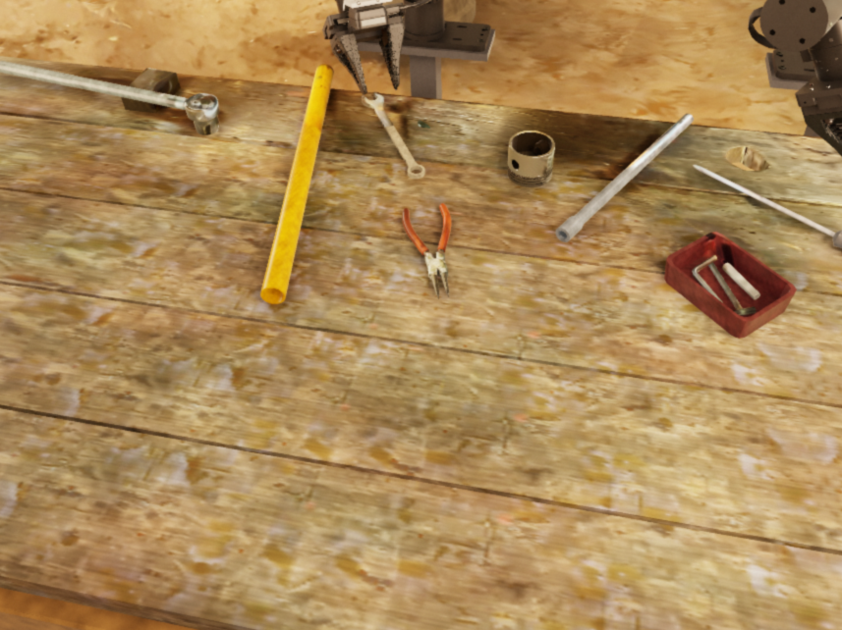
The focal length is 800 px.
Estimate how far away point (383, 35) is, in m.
1.07
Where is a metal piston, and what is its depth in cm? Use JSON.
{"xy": [536, 149], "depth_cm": 98.0}
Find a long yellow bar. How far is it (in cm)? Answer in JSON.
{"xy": [312, 128], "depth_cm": 102.2}
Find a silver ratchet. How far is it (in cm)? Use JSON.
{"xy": [196, 107], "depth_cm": 103.0}
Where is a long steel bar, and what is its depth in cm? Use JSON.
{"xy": [577, 222], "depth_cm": 89.3}
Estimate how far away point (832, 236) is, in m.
0.88
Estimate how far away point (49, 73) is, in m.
1.10
